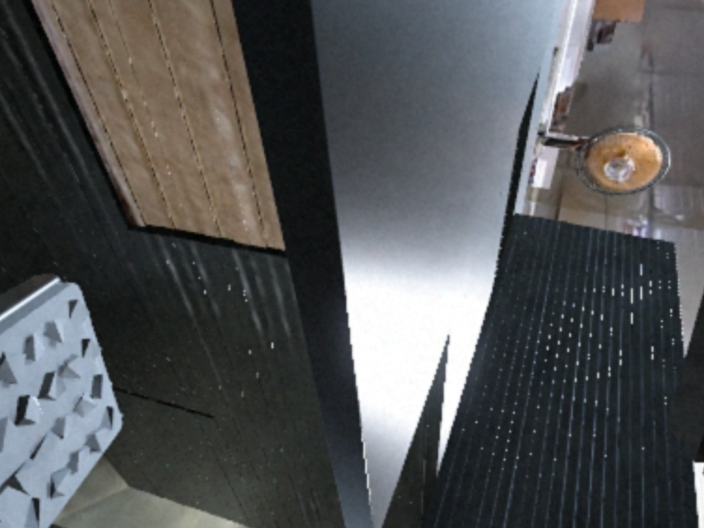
**Question:** How far apart are the fingertips and point (257,210) (centimeters)? Round it. Number only.
**Answer:** 37

**Question:** How far to the side of the end effector does point (148,176) lie (centimeters)? Round it.
**Answer:** left by 20

**Question:** Which way is point (135,195) from the gripper, left or right?
**Answer:** left

**Question:** Point (135,195): still ahead of the fingertips after they advance 20 centimeters in the direction they face? (yes/no)
**Answer:** yes

**Question:** how far ahead of the gripper tips is point (148,176) along its axis
Give it in centimeters. Round it. Number only.
**Answer:** 37

